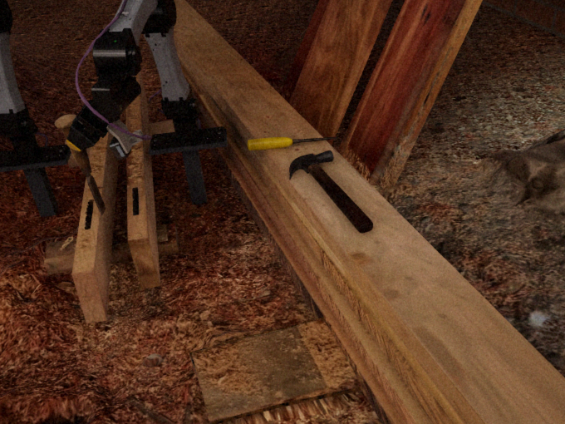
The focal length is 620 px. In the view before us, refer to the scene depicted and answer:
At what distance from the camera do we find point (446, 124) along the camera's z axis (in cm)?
204.2

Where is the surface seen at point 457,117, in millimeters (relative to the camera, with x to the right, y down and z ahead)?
(584, -315, 2074)

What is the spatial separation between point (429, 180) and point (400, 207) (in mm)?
151

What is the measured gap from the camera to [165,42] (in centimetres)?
143.2

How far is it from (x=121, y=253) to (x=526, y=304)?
975 mm

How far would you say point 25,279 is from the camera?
4.912ft

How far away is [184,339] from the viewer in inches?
54.40

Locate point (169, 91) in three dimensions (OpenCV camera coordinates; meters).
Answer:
(-0.280, -0.300, 1.535)

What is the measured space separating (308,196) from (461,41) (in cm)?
62.7

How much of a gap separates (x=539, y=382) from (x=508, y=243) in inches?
25.94

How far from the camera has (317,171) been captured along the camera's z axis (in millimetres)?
1398

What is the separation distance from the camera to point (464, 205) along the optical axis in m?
1.68

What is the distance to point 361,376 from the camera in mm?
1192

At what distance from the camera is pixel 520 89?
7.250ft

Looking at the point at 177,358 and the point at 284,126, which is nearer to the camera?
the point at 177,358

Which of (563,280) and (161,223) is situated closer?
(563,280)

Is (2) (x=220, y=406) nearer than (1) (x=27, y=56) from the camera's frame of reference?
Yes
